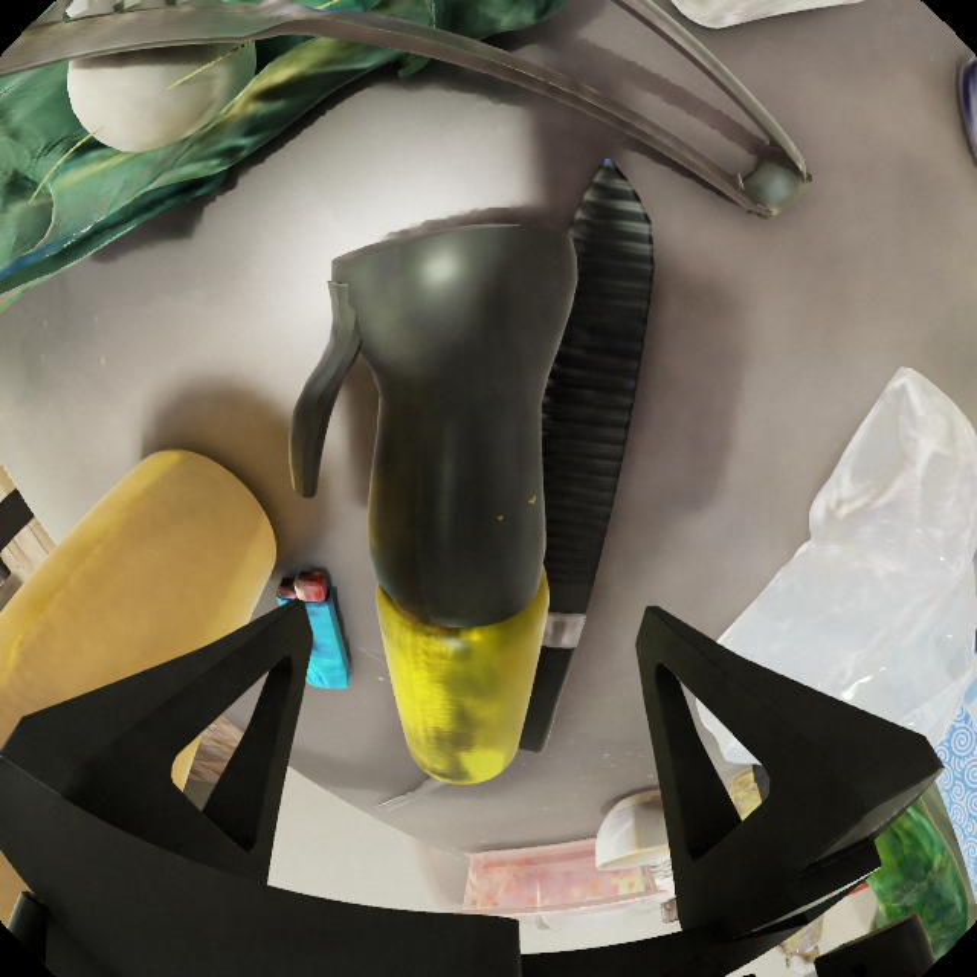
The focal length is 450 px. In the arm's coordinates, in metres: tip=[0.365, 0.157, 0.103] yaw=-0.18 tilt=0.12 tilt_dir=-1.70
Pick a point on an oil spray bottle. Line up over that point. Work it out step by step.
Oil spray bottle: pixel (466, 721)
Where the gripper would land: (474, 591)
Offset right in the picture ≈ -0.003 m
Offset up in the picture ≈ -0.064 m
Picture right, in the arm's axes = (cos(yaw), sin(yaw)) = (cos(-0.18), sin(-0.18)) = (0.984, -0.179)
Picture up, in the arm's axes = (-sin(yaw), cos(yaw)) = (0.179, 0.984)
Move = offset right * picture right + offset up * picture up = -0.003 * (0.984, -0.179) + (-0.064) * (0.179, 0.984) = (-0.014, -0.062) m
New position = tip + move = (0.365, 0.157) + (-0.014, -0.062) = (0.351, 0.095) m
Length of the move = sqrt((-0.014)^2 + (-0.062)^2) = 0.064 m
Lined up to begin with (within 0.02 m)? 0.064 >= 0.02, so no
